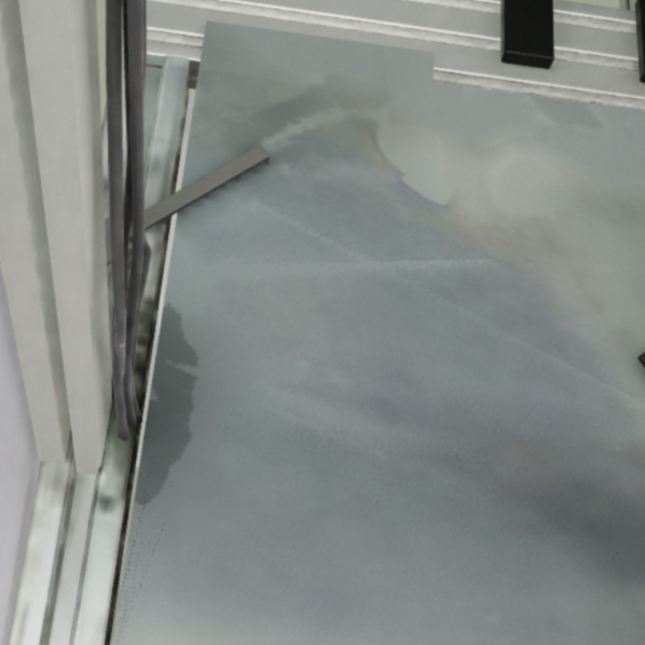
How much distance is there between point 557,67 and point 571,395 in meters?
0.225

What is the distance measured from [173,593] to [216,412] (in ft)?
0.314

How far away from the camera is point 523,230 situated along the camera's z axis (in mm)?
733

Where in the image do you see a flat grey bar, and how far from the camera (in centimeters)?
(196, 187), 71.1 centimeters

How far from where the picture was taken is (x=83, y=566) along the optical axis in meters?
0.618

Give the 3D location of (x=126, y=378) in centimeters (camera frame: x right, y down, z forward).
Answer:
(-8.9, 2.5, 57.8)

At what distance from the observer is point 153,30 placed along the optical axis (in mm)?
766

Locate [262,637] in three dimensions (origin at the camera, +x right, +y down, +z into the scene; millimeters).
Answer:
(-29, 151, 613)

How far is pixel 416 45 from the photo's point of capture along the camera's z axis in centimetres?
78.6

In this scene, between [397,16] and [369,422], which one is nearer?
[369,422]

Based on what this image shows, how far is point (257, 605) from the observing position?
61.9 centimetres

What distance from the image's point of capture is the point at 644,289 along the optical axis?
0.726 meters

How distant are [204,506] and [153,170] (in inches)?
7.81

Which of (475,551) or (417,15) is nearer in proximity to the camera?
(475,551)

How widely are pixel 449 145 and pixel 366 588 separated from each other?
27.1cm

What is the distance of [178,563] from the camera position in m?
0.623

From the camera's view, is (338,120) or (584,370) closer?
(584,370)

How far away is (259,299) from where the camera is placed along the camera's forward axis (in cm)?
69.1
